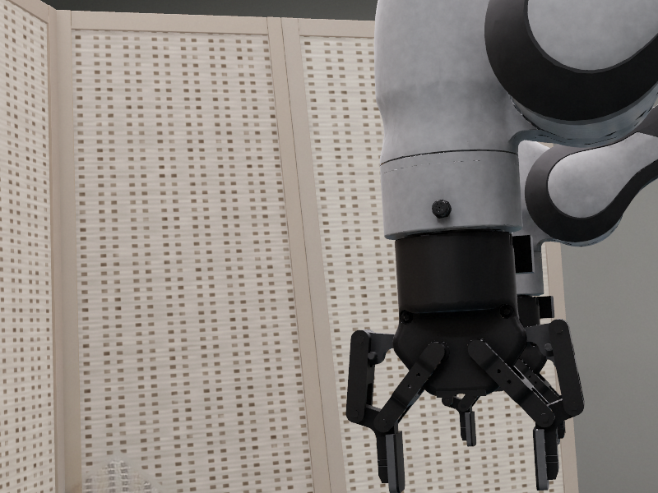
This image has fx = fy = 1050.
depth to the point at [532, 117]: 0.63 metres
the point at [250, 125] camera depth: 2.01 metres
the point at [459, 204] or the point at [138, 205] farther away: the point at [138, 205]
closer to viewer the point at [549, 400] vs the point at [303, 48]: the point at [549, 400]
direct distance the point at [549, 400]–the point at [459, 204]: 0.55 metres
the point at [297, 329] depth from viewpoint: 1.99 metres
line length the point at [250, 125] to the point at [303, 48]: 0.19 metres
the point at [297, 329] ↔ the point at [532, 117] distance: 1.40 metres
